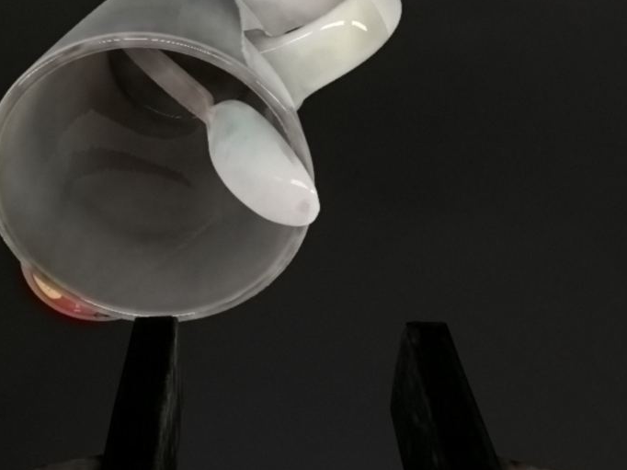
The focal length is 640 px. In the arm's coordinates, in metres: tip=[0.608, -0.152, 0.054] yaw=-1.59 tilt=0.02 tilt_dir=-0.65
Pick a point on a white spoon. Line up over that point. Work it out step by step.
White spoon: at (260, 153)
Spot straight below the gripper: (270, 192)
Gap right in the image ≈ -0.002 m
Gap up in the image ≈ 0.008 m
Image right, in the arm's axes = (cos(yaw), sin(yaw)) = (cos(-1.59), sin(-1.59)) = (-0.019, -1.000)
Image up, in the arm's axes = (-sin(yaw), cos(yaw)) = (1.000, -0.019)
Move = gap right * image right + gap up * image up = -0.002 * (-0.019, -1.000) + 0.008 * (1.000, -0.019) = (0.008, 0.002) m
New position = tip + move = (0.608, -0.152) + (0.008, 0.002) = (0.616, -0.150) m
Length of the move = sqrt(0.008^2 + 0.002^2) = 0.008 m
Lined up to begin with (within 0.02 m)? 0.008 < 0.02, so yes
